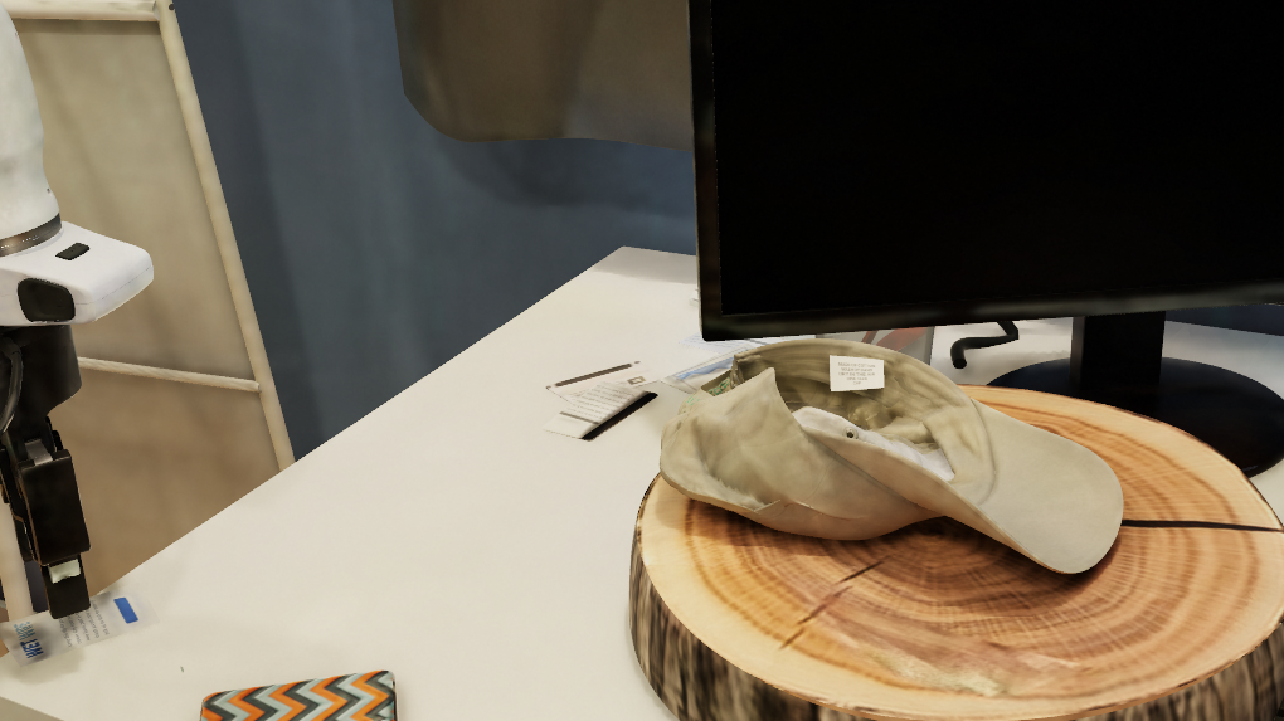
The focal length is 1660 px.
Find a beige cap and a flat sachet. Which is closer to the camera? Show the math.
Beige cap: at (791, 449), depth ≈ 85.0 cm
Flat sachet: at (20, 642), depth ≈ 97.0 cm
Compare the depths: 85.0 < 97.0
Closer: beige cap
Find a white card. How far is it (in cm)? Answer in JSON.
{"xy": [612, 400], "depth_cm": 121.4}
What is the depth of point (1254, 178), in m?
1.03
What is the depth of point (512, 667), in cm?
90.9
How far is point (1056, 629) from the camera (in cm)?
79.0
